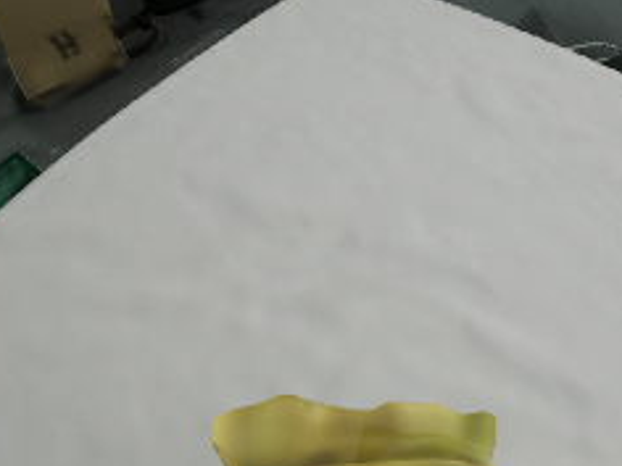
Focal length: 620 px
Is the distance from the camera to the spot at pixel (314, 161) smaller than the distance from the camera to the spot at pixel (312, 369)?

No

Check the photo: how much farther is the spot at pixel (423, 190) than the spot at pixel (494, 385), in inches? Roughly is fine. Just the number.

4

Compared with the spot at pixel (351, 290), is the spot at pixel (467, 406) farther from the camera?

No

